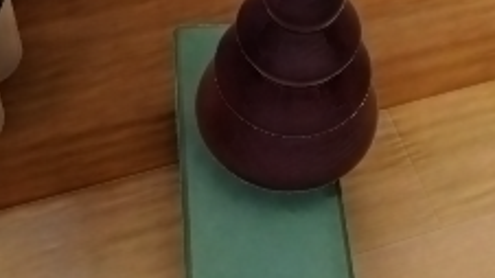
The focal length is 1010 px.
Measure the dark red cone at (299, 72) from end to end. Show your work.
Physical size: about 3.3 cm
Opposite edges: (228, 28), (378, 122)
Apparent size = sqrt((378 - 228)^2 + (122 - 28)^2) = 177 px
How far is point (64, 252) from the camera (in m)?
0.208
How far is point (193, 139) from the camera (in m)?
0.190
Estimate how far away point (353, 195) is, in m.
0.220
